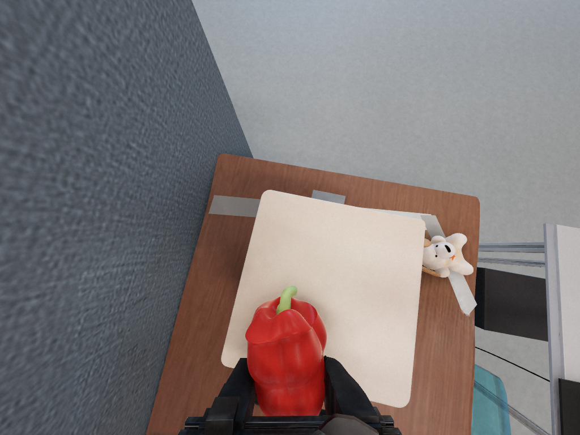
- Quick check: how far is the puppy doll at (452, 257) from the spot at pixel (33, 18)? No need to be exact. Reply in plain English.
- Roughly 0.39 meters.
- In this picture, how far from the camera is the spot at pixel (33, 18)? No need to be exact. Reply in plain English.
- Around 0.09 meters.
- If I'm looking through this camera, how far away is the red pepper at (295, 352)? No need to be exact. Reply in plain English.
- Estimated at 0.10 meters.
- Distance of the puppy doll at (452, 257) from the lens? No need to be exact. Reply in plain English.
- Roughly 0.23 meters from the viewpoint.
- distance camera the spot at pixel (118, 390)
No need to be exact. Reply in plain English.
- That's 0.18 meters.
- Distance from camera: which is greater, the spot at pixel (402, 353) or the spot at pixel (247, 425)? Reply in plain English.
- The spot at pixel (402, 353) is the more distant one.
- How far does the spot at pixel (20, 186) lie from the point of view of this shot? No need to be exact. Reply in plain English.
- About 0.09 meters.
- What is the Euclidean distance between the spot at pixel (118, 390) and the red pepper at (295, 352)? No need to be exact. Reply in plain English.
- Straight line: 0.21 meters.
